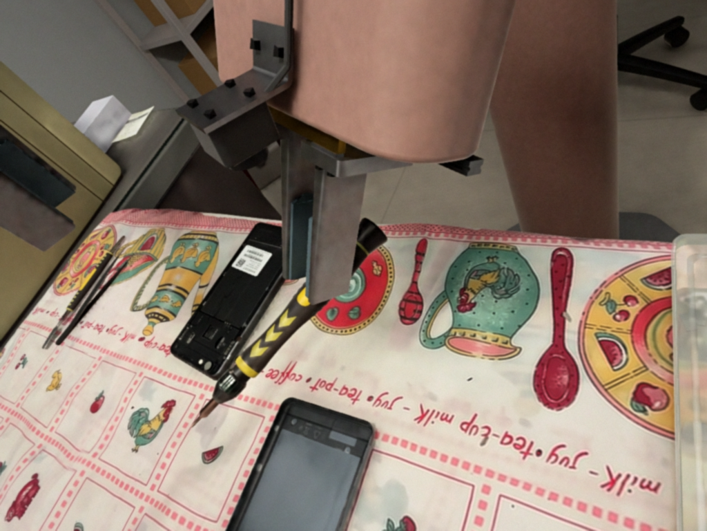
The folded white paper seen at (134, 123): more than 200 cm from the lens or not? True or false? False
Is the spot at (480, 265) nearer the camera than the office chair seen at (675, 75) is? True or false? True
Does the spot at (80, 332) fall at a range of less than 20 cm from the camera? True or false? False
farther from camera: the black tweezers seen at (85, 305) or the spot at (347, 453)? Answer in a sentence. Comparing the black tweezers seen at (85, 305) with the spot at (347, 453), the object at greater depth is the black tweezers seen at (85, 305).
